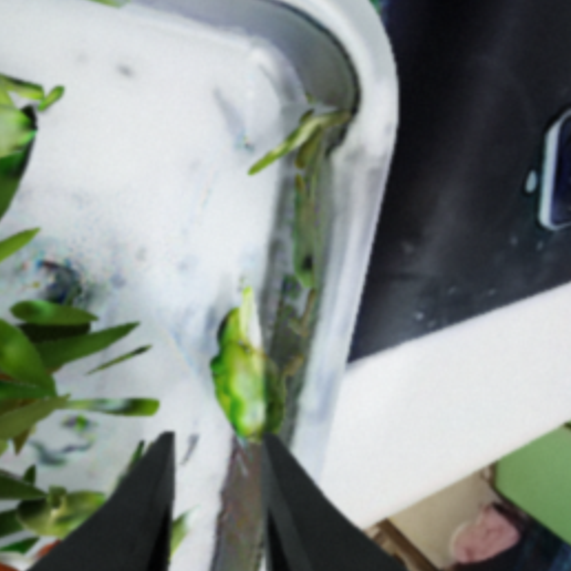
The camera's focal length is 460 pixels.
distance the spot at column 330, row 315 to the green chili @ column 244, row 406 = 4 centimeters
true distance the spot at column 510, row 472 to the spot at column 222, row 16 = 193 centimeters
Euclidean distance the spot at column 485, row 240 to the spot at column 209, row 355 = 12 centimeters
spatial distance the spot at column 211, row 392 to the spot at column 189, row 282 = 4 centimeters
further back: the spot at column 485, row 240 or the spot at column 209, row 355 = the spot at column 485, row 240
